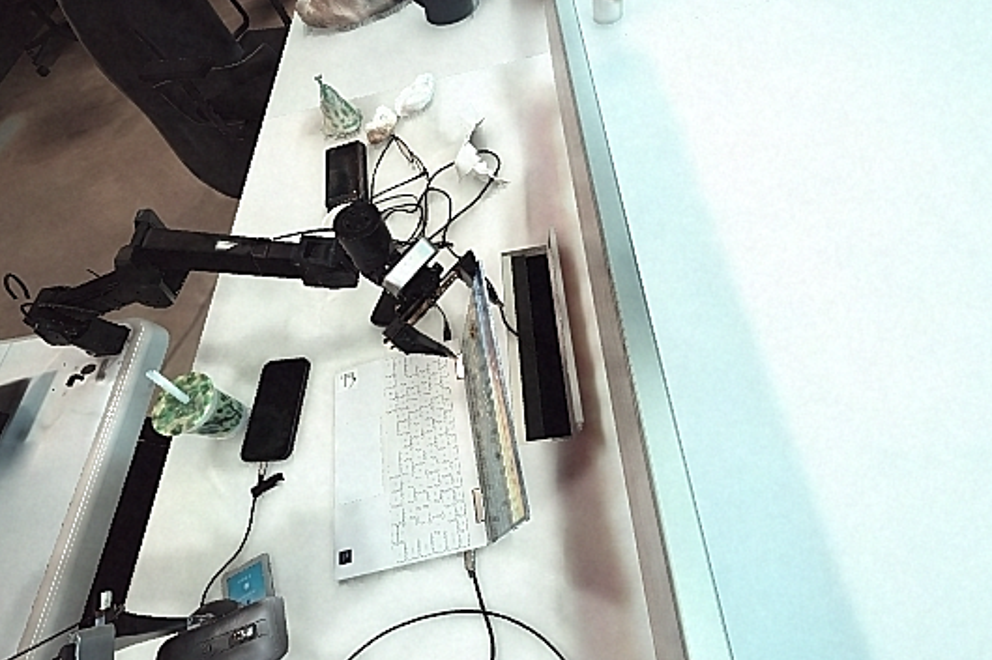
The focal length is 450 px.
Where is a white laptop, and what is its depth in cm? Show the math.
Pixel: (427, 487)
Edge pixels: (382, 359), (411, 562)
Size in the image = √((411 - 382)² + (562 - 359)²) = 205 px
Physical size ≈ 29.4 cm
Distance = focal length · physical size / size in the image = 450 · 29.4 / 205 = 64.5 cm
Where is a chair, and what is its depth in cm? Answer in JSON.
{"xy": [242, 79], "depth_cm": 162.8}
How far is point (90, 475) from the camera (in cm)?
71.8
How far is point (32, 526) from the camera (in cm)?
68.9
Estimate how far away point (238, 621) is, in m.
0.431
